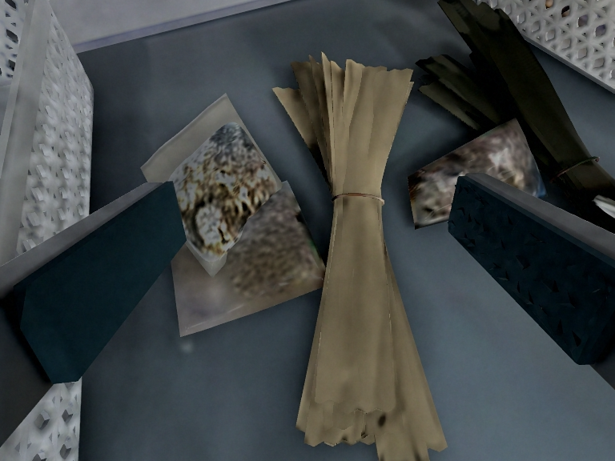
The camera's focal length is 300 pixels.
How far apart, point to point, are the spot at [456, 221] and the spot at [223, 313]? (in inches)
about 4.6 in
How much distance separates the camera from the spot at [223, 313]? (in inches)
about 6.0 in
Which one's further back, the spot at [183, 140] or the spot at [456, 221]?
the spot at [183, 140]
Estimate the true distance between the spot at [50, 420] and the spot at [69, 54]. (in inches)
about 7.8 in
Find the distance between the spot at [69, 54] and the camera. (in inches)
about 7.2 in
